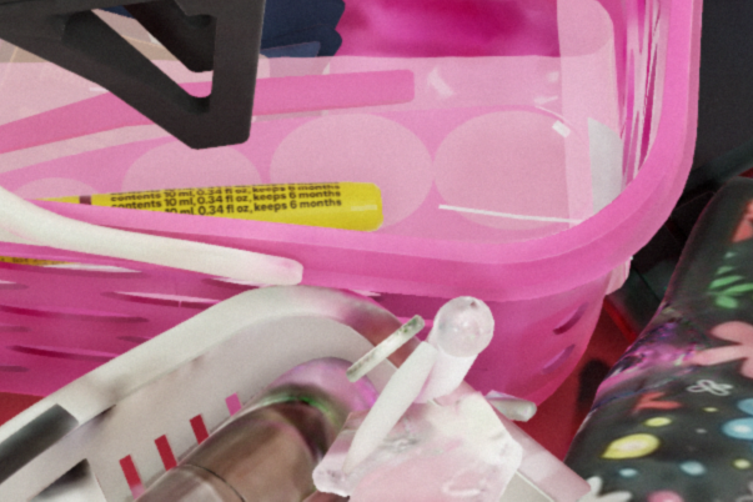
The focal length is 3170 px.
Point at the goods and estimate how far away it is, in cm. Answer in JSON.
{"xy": [427, 445], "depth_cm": 69.5}
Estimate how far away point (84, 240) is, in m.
0.70
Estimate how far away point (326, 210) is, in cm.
79.6
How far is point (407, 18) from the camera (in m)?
0.88
